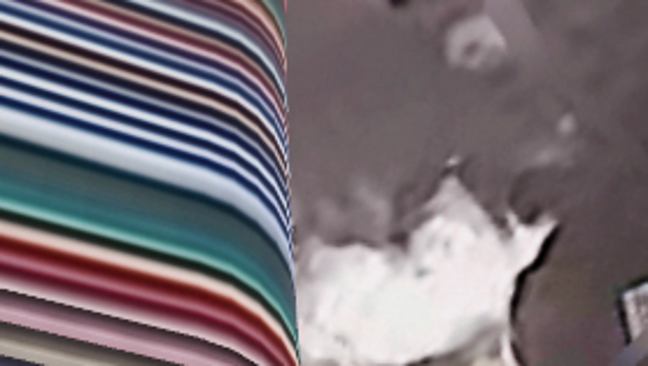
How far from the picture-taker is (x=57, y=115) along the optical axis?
0.404m

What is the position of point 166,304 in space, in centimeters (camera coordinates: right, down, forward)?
(-3.8, 2.9, 33.9)

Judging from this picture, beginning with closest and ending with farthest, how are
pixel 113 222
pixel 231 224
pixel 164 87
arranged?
pixel 113 222, pixel 231 224, pixel 164 87

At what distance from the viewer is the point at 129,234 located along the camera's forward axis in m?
0.361

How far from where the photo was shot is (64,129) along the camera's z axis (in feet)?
1.305

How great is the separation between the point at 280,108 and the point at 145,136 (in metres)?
0.097

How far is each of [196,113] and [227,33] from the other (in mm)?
74

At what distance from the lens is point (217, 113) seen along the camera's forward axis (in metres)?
0.447

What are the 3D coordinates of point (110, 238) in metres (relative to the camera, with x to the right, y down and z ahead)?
(-0.054, 0.014, 0.356)

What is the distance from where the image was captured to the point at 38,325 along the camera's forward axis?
1.038 ft

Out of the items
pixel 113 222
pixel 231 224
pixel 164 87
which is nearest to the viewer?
pixel 113 222

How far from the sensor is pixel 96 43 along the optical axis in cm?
45.6

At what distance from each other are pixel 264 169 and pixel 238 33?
90 mm

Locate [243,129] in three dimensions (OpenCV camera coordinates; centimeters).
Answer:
(-2.6, -1.7, 44.8)

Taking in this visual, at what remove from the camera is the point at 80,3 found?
47.7 cm

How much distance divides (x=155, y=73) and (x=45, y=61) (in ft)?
0.127

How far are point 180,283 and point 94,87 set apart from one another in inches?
3.99

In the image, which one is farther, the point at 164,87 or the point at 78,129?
the point at 164,87

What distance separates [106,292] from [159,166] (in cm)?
7.3

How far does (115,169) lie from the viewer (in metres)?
0.389

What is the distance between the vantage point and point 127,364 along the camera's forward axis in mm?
311

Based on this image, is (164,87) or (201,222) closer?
(201,222)
